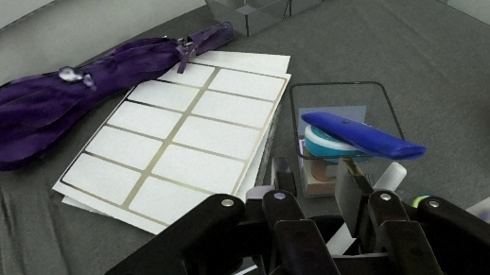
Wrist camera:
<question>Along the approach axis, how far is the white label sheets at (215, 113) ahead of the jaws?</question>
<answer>0.272 metres</answer>
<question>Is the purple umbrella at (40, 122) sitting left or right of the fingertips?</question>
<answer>left</answer>
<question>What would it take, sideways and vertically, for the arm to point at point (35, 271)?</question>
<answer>0.259 metres to the left, then 0.163 metres down</answer>
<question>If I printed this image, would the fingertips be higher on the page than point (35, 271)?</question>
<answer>yes</answer>
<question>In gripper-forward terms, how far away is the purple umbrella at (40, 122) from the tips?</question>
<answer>0.202 metres</answer>
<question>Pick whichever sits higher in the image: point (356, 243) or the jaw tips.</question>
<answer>the jaw tips</answer>
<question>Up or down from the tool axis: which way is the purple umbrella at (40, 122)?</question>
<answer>down</answer>
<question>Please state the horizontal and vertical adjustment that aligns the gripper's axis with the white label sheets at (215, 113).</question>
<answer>0.077 metres to the left, then 0.048 metres down</answer>
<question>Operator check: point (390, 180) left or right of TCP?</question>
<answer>right</answer>
